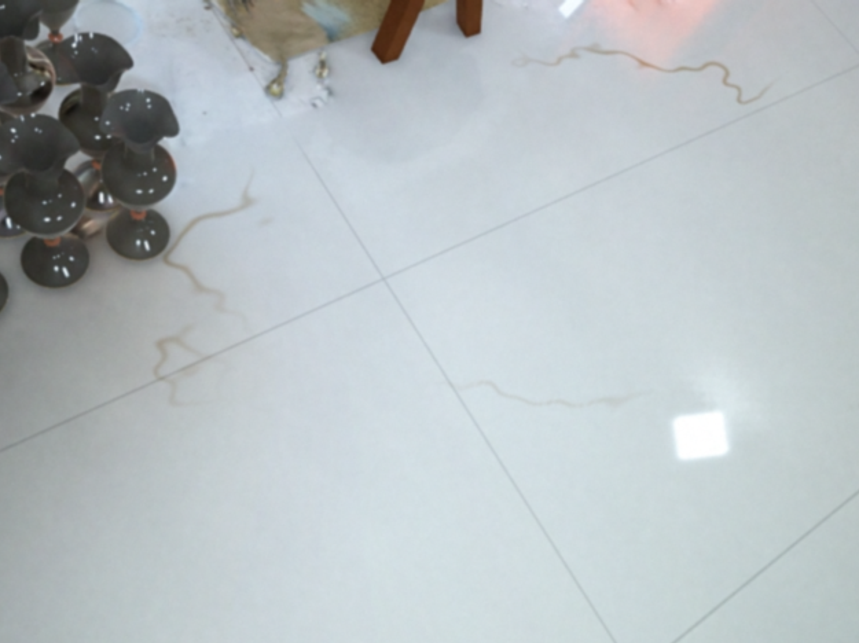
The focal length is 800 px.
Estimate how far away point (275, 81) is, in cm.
120.3
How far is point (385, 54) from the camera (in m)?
1.279
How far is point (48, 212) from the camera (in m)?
0.867
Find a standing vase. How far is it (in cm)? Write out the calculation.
Location: (132, 175)
Edges: (100, 175), (177, 175)
Apparent size = 177 − 100 = 77 px
Real size ≈ 8.6 cm
Distance from the camera = focal length × real size / apparent size = 800 × 8.6 / 77 = 89.4 cm
